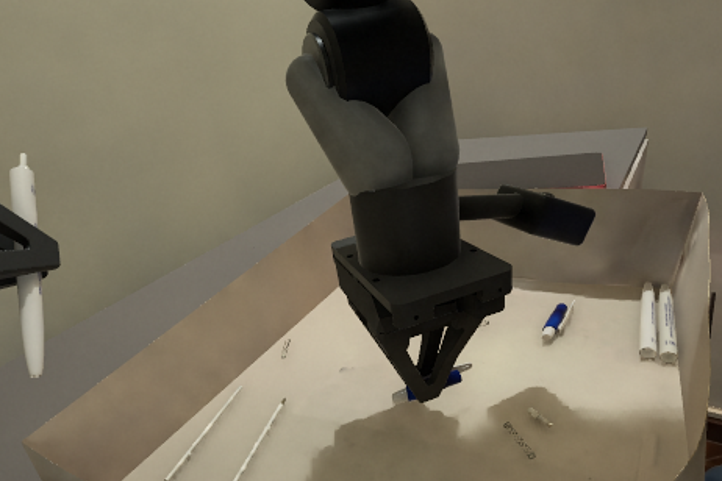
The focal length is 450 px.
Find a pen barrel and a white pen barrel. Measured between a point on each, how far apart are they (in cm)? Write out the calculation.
Pen barrel: at (649, 345), depth ≈ 32.1 cm
White pen barrel: at (28, 305), depth ≈ 20.0 cm
Difference across the image ≈ 36.4 cm
Depth difference = 32.1 - 20.0 = 12.1 cm
Total distance = √(difference across the image² + depth difference²) = √(36.4² + 12.1²) = 38.4 cm
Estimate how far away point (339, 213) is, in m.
0.505
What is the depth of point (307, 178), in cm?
106.3
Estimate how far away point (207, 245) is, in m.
0.846
